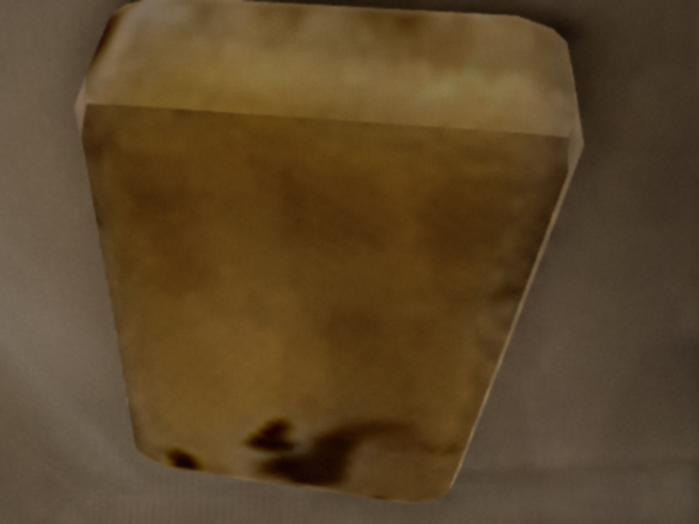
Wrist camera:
The yellow block sideways from the fingers: how far in mm? Digits only. Count right as positive.

-8

How far is the yellow block in front of your fingers, counting only the direction they point in mm? Digits only.

15

pixel (x=345, y=122) less than 70 millimeters from the end effector fingertips
(Y/N)

Y

